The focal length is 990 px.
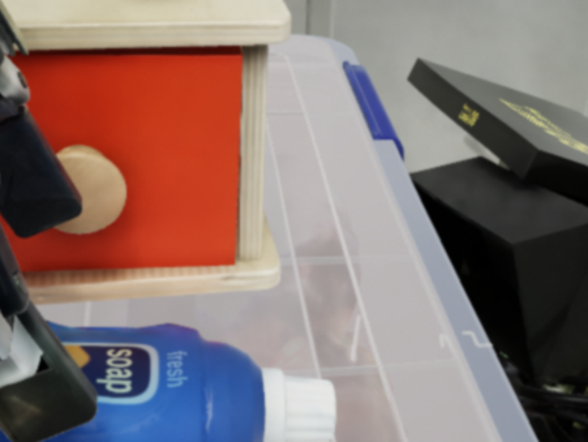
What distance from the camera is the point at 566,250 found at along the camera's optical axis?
1.714 feet

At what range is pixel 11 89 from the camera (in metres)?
0.268

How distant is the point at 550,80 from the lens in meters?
1.503

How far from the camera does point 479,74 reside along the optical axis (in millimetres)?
1484

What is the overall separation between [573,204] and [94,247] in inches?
11.85

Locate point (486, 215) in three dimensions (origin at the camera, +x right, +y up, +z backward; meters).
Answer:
(0.112, 0.003, -0.573)

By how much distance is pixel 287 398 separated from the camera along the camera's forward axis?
288 millimetres

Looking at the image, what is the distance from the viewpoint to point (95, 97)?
338mm

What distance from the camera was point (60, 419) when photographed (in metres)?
0.228

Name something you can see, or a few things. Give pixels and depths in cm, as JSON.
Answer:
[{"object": "flat black box", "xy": [566, 142], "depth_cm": 67.5}]

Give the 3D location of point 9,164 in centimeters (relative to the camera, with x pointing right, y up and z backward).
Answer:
(-8.1, 1.6, -28.4)

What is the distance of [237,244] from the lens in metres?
0.387
